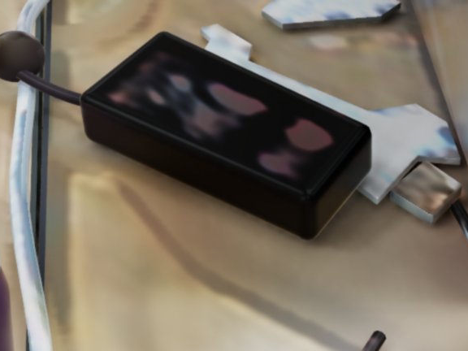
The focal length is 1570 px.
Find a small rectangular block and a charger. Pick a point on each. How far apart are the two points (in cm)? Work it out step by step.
Small rectangular block: pixel (411, 192), depth ≈ 71.2 cm
Charger: pixel (246, 120), depth ≈ 71.4 cm
Offset across the image ≈ 8.2 cm
Depth offset = 71.4 - 71.2 = 0.2 cm
Distance = √(offset across the image² + depth offset²) = √(8.2² + 0.2²) = 8.2 cm
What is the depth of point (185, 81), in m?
0.738
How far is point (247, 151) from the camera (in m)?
0.699
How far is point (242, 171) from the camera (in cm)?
69.2
